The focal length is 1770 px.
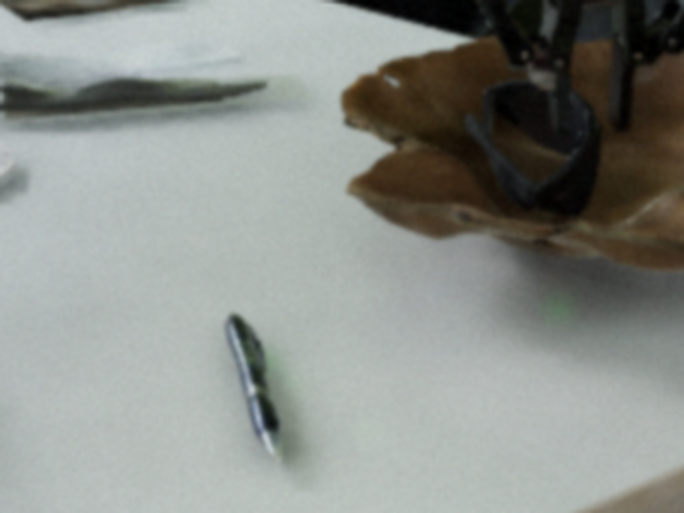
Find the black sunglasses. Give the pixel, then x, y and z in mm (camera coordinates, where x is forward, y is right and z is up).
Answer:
(586, 157), at (920, 125, 51)

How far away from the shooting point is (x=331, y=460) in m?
0.705

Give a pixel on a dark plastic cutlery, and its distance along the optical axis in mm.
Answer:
[16, 103], 1132 mm

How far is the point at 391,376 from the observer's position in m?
0.776

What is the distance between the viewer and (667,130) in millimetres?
1019

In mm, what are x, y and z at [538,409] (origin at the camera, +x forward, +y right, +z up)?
(744, 81, -64)

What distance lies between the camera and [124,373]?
2.572 feet

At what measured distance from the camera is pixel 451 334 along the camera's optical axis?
81.6 centimetres

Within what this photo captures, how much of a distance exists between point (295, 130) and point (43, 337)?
33.0cm

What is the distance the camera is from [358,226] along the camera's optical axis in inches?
37.35

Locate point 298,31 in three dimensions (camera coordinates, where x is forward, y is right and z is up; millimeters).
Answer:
(1340, -33, 170)

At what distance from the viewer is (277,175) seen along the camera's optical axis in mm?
1030

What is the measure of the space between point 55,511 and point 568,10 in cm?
39.8

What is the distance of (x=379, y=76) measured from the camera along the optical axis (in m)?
1.012

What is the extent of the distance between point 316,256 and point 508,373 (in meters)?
0.166
